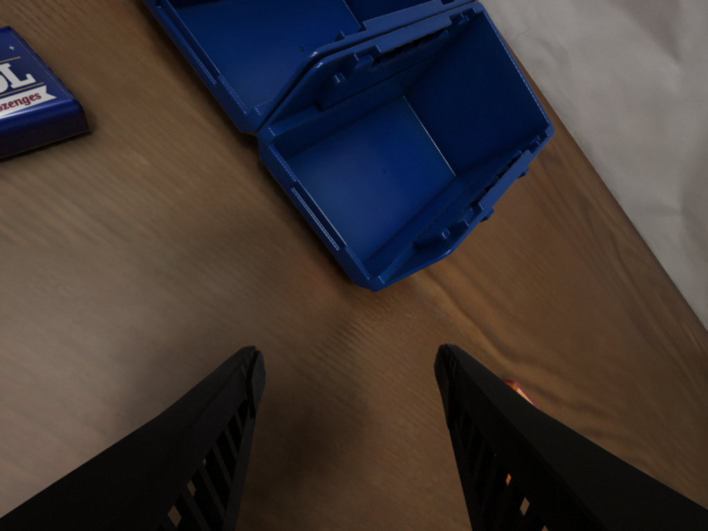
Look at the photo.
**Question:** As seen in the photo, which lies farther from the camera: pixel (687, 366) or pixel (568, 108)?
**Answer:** pixel (687, 366)

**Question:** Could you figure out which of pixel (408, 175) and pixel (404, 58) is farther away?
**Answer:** pixel (408, 175)

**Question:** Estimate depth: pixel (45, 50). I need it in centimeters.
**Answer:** 15.3 cm

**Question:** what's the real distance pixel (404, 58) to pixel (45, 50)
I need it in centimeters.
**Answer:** 17.7 cm

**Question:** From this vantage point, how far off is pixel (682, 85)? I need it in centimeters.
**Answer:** 34.6 cm

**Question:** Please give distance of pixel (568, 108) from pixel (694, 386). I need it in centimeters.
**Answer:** 44.5 cm

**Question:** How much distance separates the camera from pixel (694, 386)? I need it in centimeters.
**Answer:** 48.1 cm

